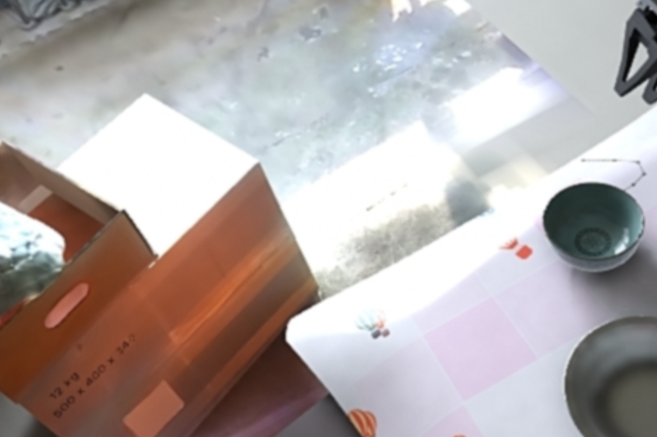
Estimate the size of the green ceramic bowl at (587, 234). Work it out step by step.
Physical span ≈ 11.0 cm
Opposite edges: (543, 226), (644, 226)
Span in the image = 644 - 543 = 101 px
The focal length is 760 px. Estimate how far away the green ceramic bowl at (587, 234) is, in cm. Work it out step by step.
Distance = focal length * physical span / span in the image = 760 * 11.0 / 101 = 82.8 cm
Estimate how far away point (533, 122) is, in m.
1.71
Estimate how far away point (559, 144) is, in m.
1.65
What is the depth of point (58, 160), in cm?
202.5
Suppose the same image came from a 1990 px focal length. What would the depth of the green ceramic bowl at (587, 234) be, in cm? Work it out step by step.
Distance = focal length * physical span / span in the image = 1990 * 11.0 / 101 = 216.7 cm
